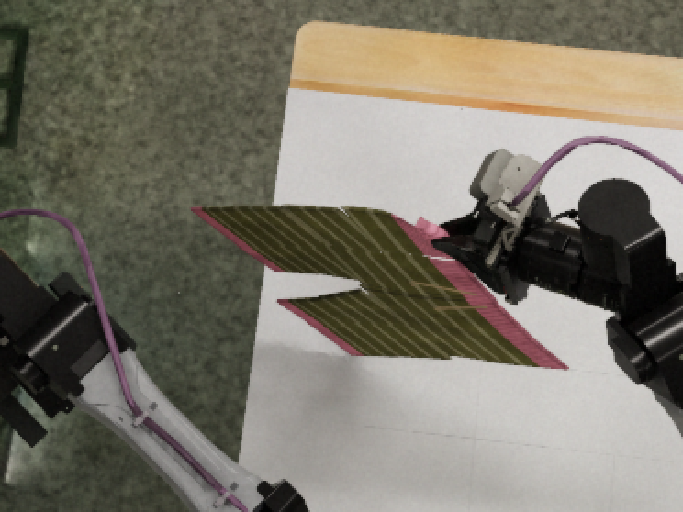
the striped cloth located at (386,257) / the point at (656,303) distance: 33 cm
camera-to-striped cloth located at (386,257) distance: 189 cm
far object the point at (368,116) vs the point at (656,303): the point at (368,116)
